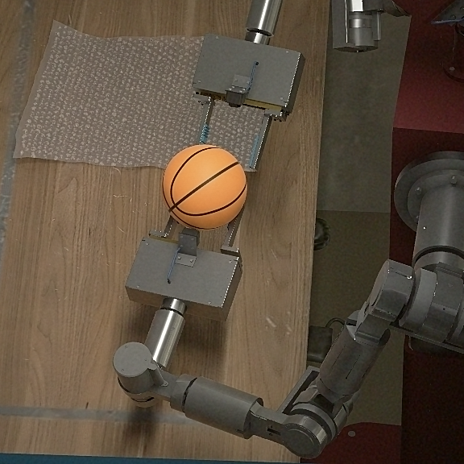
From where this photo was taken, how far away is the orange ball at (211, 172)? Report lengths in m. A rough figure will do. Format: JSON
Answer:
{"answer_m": 3.9}
